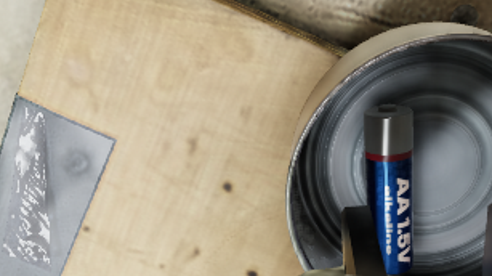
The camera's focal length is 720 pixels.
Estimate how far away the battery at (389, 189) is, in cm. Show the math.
Physical size ~ 1.4 cm
Edges: (365, 189), (413, 189)
Size in the image = 413 - 365 = 48 px
Depth = focal length * physical size / size in the image = 720 * 1.4 / 48 = 21.0 cm
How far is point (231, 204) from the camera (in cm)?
22.7
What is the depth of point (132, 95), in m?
0.214
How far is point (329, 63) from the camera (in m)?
0.209
